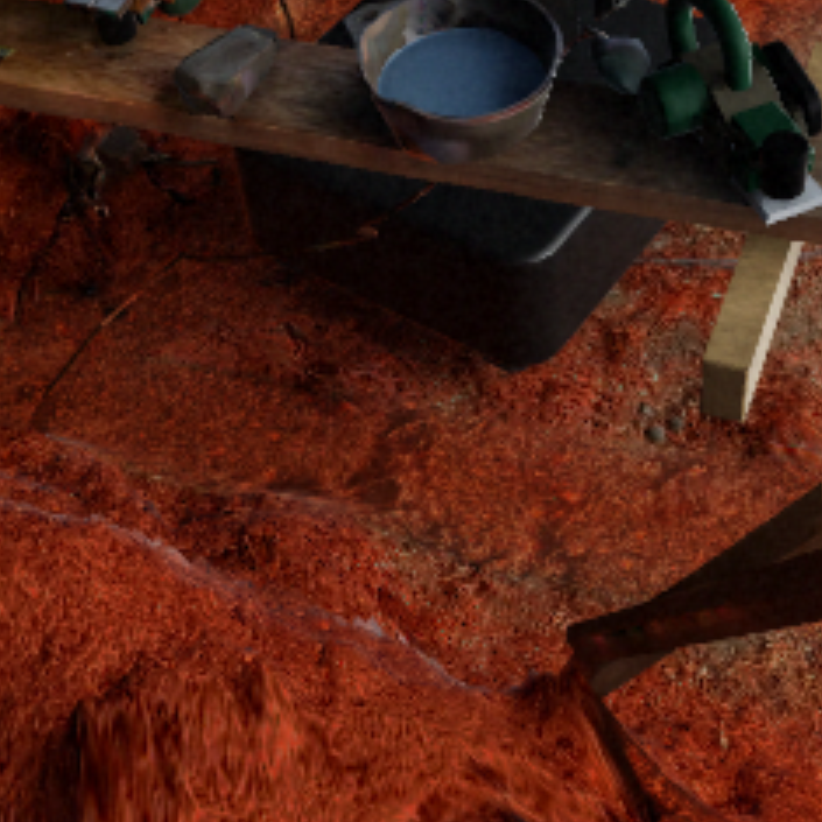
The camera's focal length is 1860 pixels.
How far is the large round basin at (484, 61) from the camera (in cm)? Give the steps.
Actual size ≈ 23.5 cm
Edge pixels: (377, 104), (556, 22)
Size in the image = √((556 - 377)² + (104 - 22)²) = 197 px
Depth = focal length × actual size / size in the image = 1860 × 23.5 / 197 = 221.9 cm
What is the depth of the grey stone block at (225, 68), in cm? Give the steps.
Actual size ≈ 12.4 cm
Edge pixels: (190, 104), (260, 35)
Size in the image = √((260 - 190)² + (104 - 35)²) = 98 px
Depth = focal length × actual size / size in the image = 1860 × 12.4 / 98 = 235.3 cm
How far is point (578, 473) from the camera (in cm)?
273.8
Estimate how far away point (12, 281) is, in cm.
301.1
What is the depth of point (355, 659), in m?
2.150
